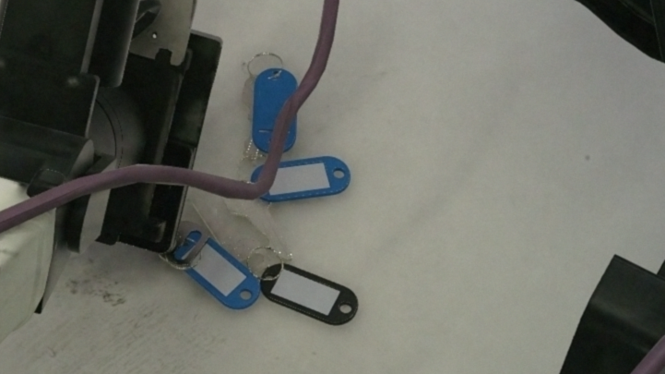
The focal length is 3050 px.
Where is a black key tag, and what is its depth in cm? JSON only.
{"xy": [320, 293], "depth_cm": 146.1}
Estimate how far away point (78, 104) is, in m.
1.24
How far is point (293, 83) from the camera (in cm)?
152.3
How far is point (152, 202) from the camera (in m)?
1.39
